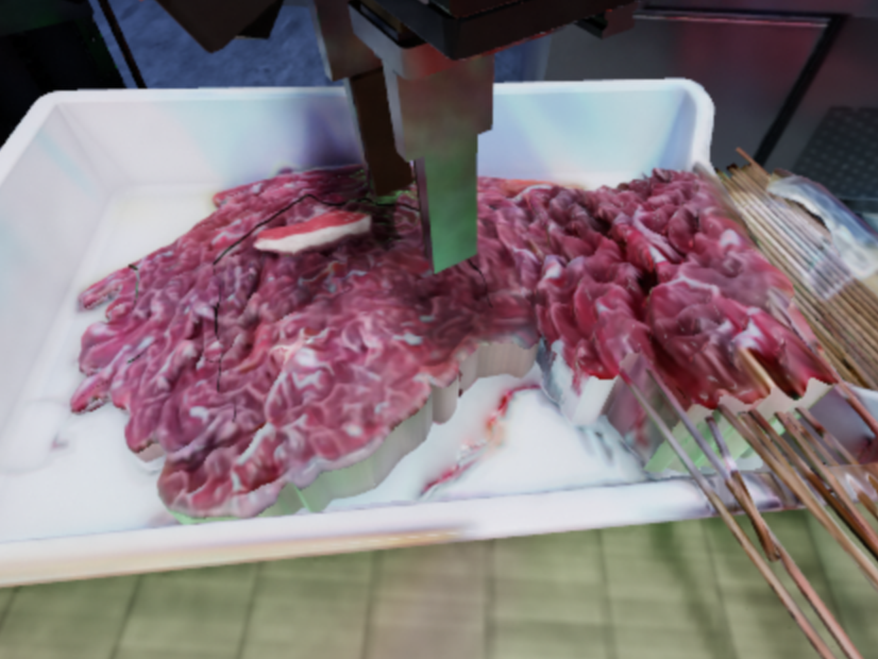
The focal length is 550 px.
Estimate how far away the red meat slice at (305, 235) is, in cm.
26.8
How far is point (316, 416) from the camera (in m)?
0.221
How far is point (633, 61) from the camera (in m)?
1.044
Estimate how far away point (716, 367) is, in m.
0.196
